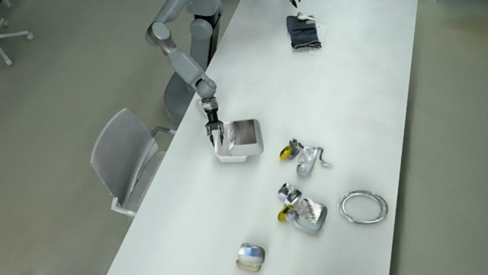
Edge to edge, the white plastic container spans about 0.17 metres.
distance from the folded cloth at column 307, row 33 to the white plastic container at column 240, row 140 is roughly 1.02 metres
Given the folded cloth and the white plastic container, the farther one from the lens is the folded cloth.
